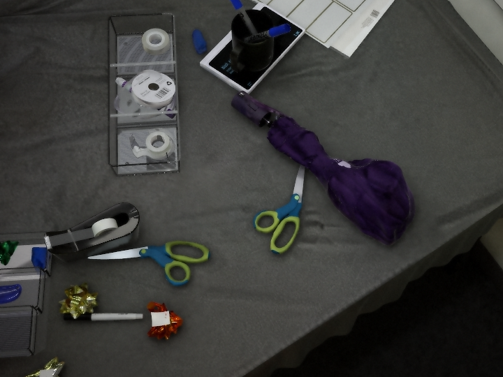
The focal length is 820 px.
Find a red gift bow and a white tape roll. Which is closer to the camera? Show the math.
Red gift bow: pixel (165, 327), depth: about 138.2 cm
White tape roll: pixel (138, 151), depth: about 154.6 cm
Depths: 138.2 < 154.6
Closer to the camera: red gift bow
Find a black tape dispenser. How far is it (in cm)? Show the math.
Position in the image: (63, 247)
Opposite edges: (52, 253), (139, 218)
Size in pixels = sqrt((139 - 52)^2 + (253 - 218)^2) = 94 px
True size: about 15.3 cm
Depth = focal length * true size / size in pixels = 820 * 15.3 / 94 = 133.5 cm
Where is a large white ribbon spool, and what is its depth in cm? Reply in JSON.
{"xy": [142, 93], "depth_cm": 156.2}
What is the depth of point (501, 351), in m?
2.197
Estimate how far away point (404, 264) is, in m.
1.506
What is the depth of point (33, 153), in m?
1.526
